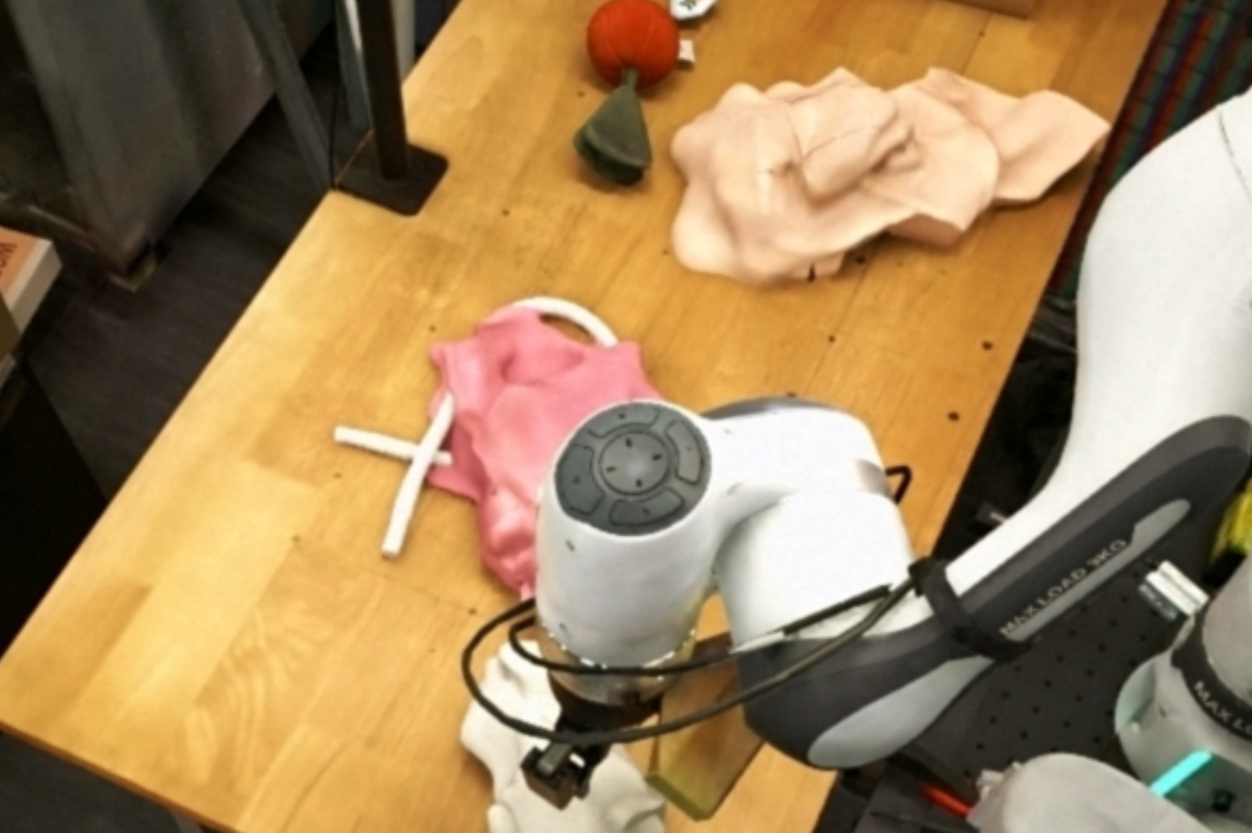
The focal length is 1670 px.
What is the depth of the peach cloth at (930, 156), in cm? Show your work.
Actual size: about 37.2 cm
Edge pixels: (683, 197), (1110, 127)
Size in the image = sqrt((1110 - 683)^2 + (197 - 127)^2) = 433 px
Depth = focal length * actual size / size in the image = 1670 * 37.2 / 433 = 143.5 cm
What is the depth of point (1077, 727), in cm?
130.7
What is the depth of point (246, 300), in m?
2.503
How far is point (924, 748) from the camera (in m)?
1.263
